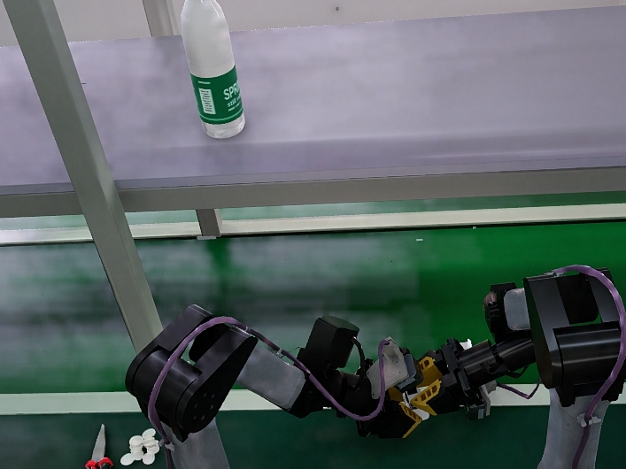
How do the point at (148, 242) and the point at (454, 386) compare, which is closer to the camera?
the point at (454, 386)
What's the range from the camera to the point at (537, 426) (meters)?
approximately 1.23 meters
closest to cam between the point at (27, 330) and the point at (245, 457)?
the point at (245, 457)
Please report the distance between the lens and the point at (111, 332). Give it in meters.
approximately 1.48 meters
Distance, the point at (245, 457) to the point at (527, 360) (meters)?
approximately 0.46 meters
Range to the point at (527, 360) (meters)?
approximately 1.13 meters
